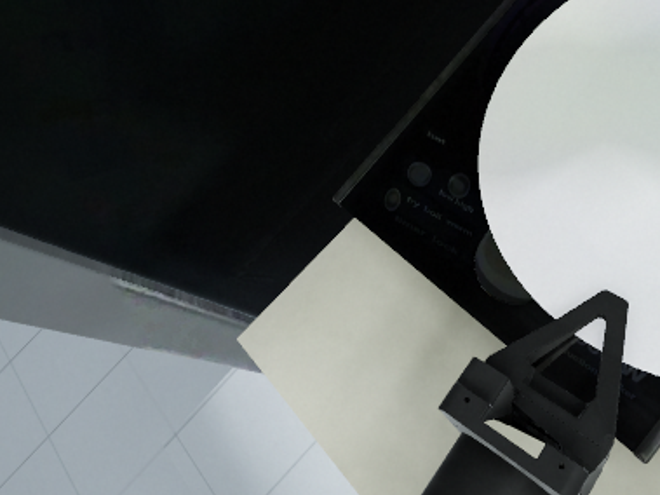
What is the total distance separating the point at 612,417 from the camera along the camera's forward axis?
0.226m

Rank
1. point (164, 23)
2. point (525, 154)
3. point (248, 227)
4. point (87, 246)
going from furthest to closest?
point (248, 227), point (87, 246), point (164, 23), point (525, 154)

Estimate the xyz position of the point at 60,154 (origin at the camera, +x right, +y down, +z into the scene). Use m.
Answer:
(-0.211, -0.077, 0.515)

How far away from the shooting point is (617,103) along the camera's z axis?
308mm

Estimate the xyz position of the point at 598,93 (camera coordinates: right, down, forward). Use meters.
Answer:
(0.166, -0.096, 0.317)

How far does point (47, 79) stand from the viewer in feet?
1.549

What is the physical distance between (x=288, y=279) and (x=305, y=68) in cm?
31.6

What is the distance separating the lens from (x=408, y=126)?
1.714 feet

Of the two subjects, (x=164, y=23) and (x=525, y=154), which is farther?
(x=164, y=23)

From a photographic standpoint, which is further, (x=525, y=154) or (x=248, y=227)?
(x=248, y=227)

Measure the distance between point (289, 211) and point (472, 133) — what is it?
0.980 feet

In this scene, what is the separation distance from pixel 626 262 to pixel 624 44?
14.6cm

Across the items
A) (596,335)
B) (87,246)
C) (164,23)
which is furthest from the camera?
(87,246)

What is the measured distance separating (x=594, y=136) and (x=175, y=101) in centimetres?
37.7

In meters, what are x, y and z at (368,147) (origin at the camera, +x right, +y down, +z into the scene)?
(0.055, -0.131, 0.734)

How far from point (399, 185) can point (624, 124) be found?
232 mm

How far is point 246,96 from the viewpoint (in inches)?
22.81

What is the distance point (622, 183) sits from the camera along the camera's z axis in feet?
0.952

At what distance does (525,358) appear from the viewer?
0.832 ft

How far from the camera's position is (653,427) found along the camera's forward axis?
1.146 feet

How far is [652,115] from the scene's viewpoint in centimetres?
29.5

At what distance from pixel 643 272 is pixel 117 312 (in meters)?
0.553

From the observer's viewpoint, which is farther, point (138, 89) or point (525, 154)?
point (138, 89)
